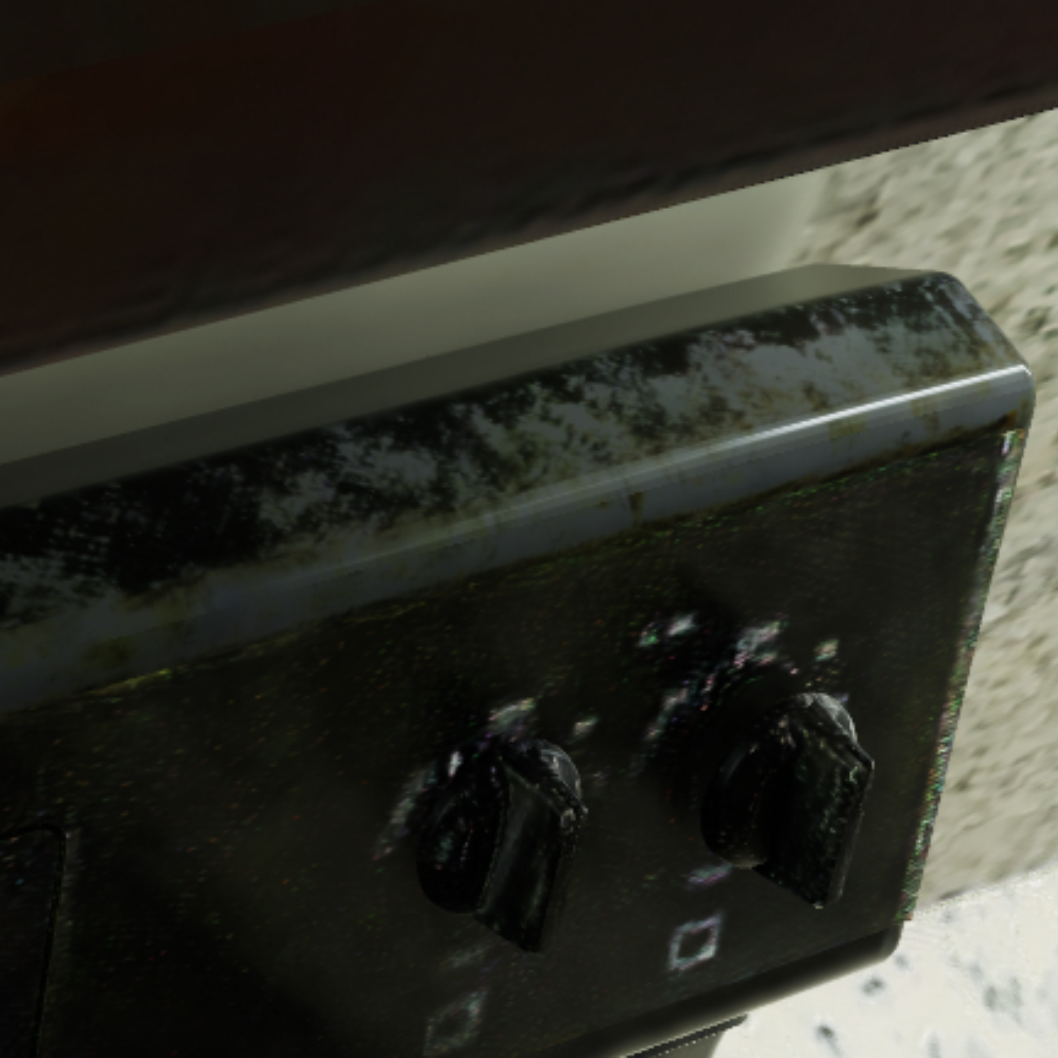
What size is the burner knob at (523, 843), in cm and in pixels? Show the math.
True span ≈ 3.3 cm
Opposite edges: (429, 820), (576, 857)
Span in pixels = √((576 - 429)² + (857 - 820)²) = 152 px
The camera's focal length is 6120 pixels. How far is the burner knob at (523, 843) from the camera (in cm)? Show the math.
Distance = focal length × true span / span in pixels = 6120 × 3.3 / 152 = 132.9 cm
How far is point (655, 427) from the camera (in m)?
1.32
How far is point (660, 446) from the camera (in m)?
1.32
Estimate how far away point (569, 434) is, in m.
1.31
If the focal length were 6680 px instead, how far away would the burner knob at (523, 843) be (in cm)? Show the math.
Distance = focal length × true span / span in pixels = 6680 × 3.3 / 152 = 145.0 cm
